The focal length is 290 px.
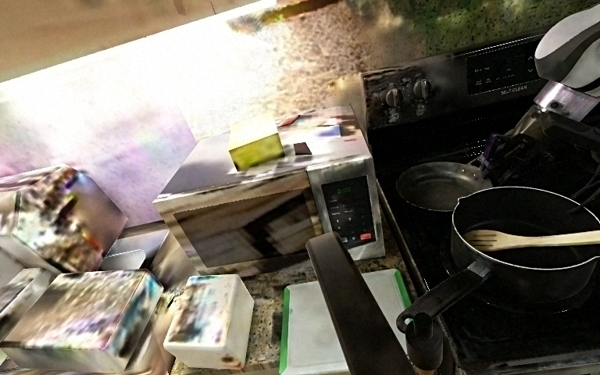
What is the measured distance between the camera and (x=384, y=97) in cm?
78.6

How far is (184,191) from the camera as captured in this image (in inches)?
24.23

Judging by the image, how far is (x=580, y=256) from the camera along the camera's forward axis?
50.1cm

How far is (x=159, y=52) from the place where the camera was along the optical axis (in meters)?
0.802

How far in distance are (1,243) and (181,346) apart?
66.9cm

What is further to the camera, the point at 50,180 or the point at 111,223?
the point at 111,223

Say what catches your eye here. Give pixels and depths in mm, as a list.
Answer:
- white container (215, 341): 517 mm
- yellow box (259, 148): 615 mm
- wooden slotted spatula (502, 241): 533 mm

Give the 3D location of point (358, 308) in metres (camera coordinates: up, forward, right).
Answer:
(-0.080, 0.189, 0.039)

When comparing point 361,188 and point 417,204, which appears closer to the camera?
point 361,188

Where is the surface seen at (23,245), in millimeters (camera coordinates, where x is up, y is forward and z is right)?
(-152, 754, -725)

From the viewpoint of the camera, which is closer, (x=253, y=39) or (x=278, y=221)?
(x=278, y=221)

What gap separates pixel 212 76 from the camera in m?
0.837

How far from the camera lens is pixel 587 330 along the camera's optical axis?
0.425 metres

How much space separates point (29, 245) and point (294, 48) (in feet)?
2.872

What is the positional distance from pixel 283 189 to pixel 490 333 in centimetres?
42.5

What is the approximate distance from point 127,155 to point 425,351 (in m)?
1.046

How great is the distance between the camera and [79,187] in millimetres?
929

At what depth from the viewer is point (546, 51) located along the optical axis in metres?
0.447
